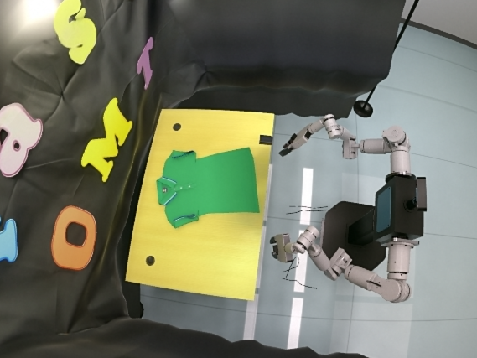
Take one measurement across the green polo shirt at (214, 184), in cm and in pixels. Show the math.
True size ≈ 61.0 cm
Opposite edges: (157, 191), (256, 180)
Size in the image = √((256 - 157)² + (191 - 180)²) = 100 px
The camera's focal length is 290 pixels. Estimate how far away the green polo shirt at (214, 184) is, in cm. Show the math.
Depth = focal length × true size / size in the image = 290 × 61.0 / 100 = 176.9 cm
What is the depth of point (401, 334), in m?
2.130
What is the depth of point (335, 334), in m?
2.165
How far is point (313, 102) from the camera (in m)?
2.410
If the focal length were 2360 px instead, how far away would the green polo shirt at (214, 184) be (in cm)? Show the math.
Depth = focal length × true size / size in the image = 2360 × 61.0 / 100 = 1439.6 cm
